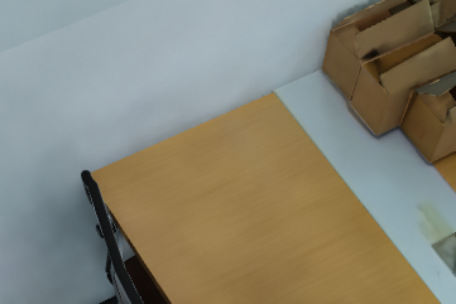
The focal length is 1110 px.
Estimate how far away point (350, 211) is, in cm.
247.3
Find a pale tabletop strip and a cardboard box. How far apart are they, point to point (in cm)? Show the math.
Pale tabletop strip: pixel (414, 231), depth ≈ 244.8 cm
Cardboard box: pixel (359, 34), depth ≈ 248.1 cm
Difference in the image plane ≈ 45.4 cm
Depth difference = 248.1 - 244.8 = 3.3 cm
Total distance = √(difference in the image plane² + depth difference²) = √(45.4² + 3.3²) = 45.5 cm
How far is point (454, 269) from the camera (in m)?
2.407
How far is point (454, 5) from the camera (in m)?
2.566
